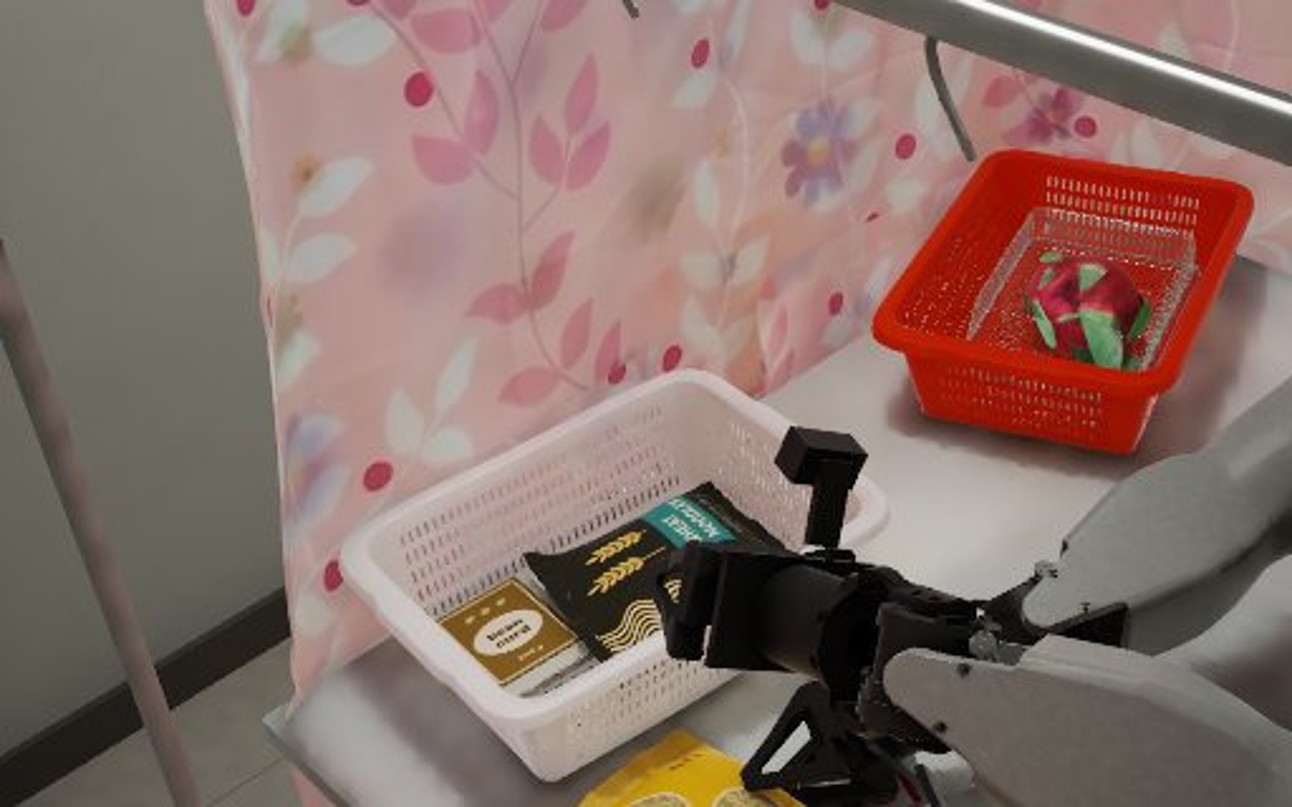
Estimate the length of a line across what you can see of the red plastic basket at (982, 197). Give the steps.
Physical size ≈ 25.8 cm
Edges: (908, 264), (1203, 323)
Size in the image = sqrt((1203 - 908)^2 + (323 - 264)^2) = 301 px
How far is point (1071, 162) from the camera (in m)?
1.702
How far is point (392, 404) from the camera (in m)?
1.317
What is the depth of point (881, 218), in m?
1.668
